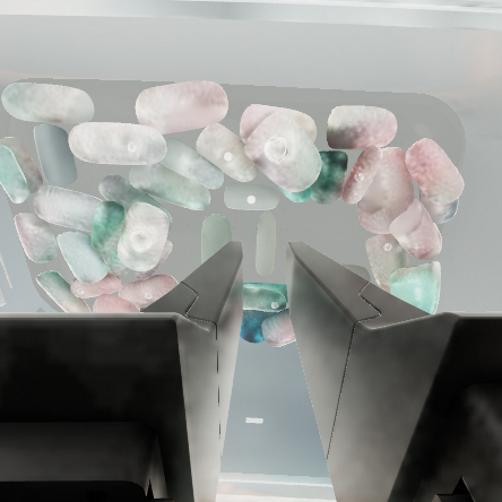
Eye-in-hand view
### How far do I need to slide sideways to line up with the mottled grey-pink rounded slab located at (x=349, y=120)? Report lengths in mm. Return JSON. Count right as positive.
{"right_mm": 21}

### What is the lateral distance, with direction, from the gripper tips to the spot at (x=161, y=165)? Report lengths in mm. Return JSON. Count right as positive.
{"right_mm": -29}

### In gripper coordinates, how is the slim press-on nail located at (x=268, y=244) offset from the fingertips? Report lengths in mm. Return JSON. Use signs: + is right and down and forward.
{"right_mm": 2, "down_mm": -1, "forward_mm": 7}

### how much do i slide the jaws over and up or down so they're lined up on the spot at (x=260, y=269)
Report lengths in mm. Return JSON. Use signs: + is right and down.
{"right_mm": -1, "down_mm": 8}

### In gripper-forward terms, how far away is the mottled grey-pink rounded slab located at (x=349, y=120) from the tips? Report lengths in mm. Return JSON.
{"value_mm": 5}

### From the fingertips, how far forward (along the gripper axis) is the spot at (x=260, y=269)? Report lengths in mm. Return JSON.
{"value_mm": 7}

